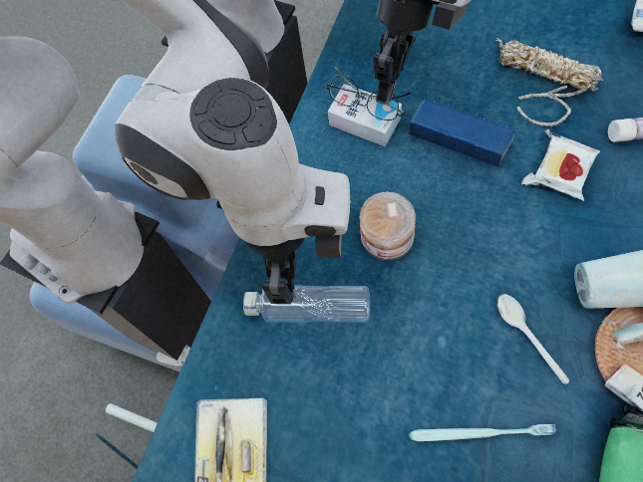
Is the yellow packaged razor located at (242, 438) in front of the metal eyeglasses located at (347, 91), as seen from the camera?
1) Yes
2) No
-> 1)
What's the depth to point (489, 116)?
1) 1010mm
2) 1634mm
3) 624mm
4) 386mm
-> 1)
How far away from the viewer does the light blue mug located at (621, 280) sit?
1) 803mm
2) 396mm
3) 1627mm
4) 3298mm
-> 1)
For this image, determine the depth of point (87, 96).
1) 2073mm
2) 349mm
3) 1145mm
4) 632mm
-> 1)
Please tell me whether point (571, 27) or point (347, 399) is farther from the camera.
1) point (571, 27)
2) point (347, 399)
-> 1)
